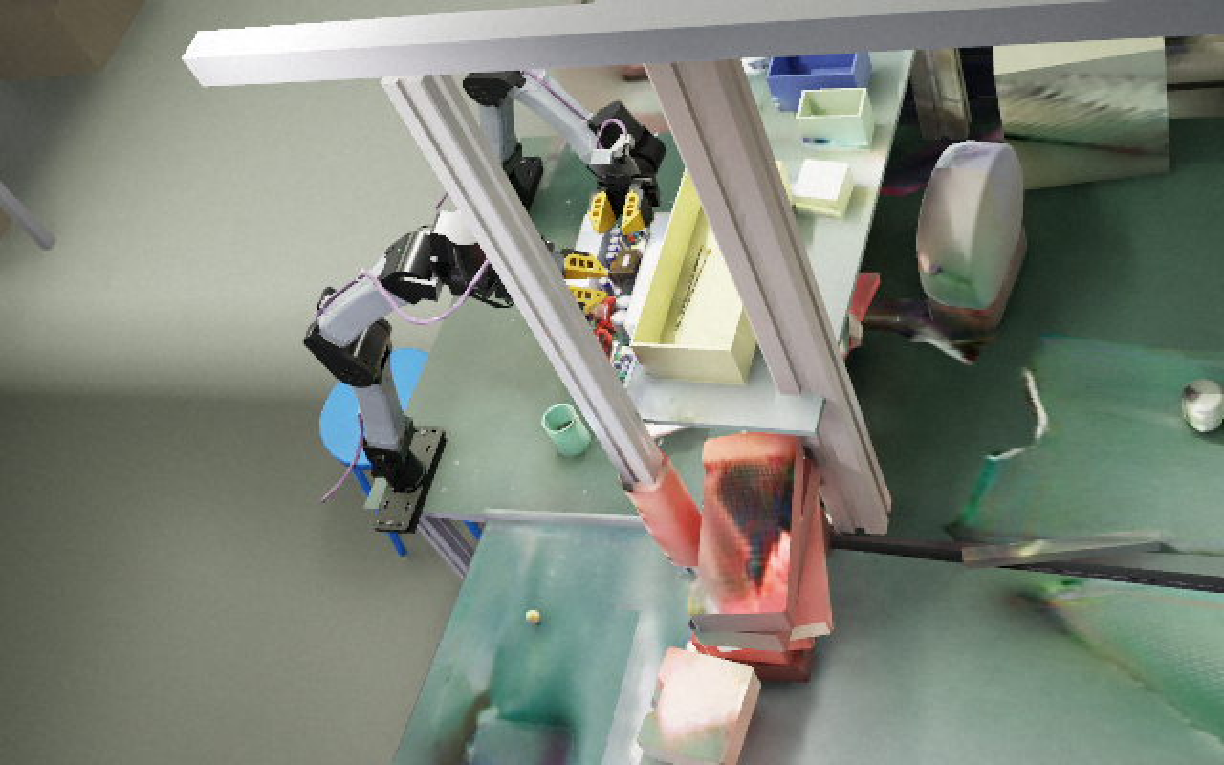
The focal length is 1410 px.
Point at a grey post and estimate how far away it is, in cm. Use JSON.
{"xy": [764, 213], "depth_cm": 149.2}
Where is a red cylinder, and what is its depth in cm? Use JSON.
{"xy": [674, 538], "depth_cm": 196.6}
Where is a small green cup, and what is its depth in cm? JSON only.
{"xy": [561, 414], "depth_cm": 227.9}
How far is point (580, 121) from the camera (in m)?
2.286
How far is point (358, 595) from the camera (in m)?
3.201
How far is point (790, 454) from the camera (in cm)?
182.5
